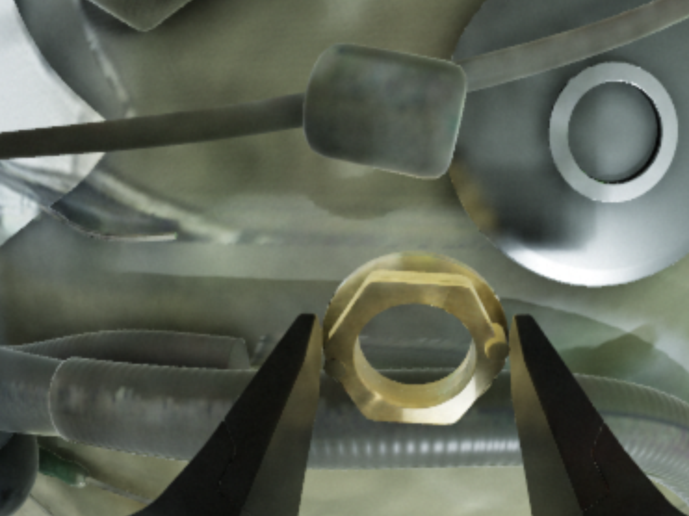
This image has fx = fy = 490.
Input: Is the silver metal washer @ (563, 106) set back farther from the camera than the brass locking nut @ (370, 286)? Reply YES or NO.
Output: YES
Input: Farther one, pixel (405, 275) or pixel (541, 490)?
Output: pixel (405, 275)
Input: Need depth of the grey cable @ (370, 116) from the camera. Spell it out.
Output: seven centimetres
